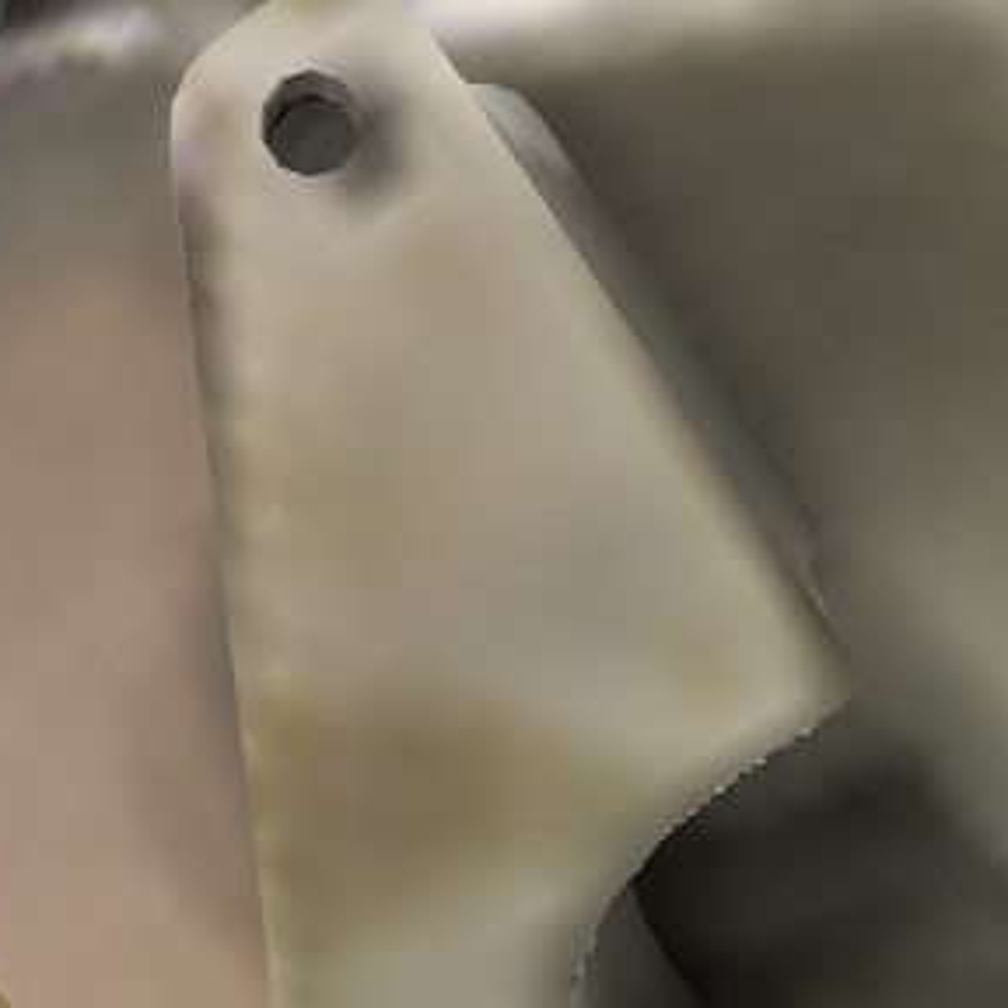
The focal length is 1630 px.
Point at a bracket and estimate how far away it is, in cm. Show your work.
Location: (544, 558)
Endpoints: (475, 98), (579, 968)
Apparent size = sqrt((579 - 475)^2 + (968 - 98)^2) = 876 px
Physical size: about 6.7 cm
Distance from the camera = focal length * physical size / apparent size = 1630 * 6.7 / 876 = 12.5 cm
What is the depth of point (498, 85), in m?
0.19
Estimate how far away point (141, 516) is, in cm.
19.8
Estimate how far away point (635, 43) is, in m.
0.18
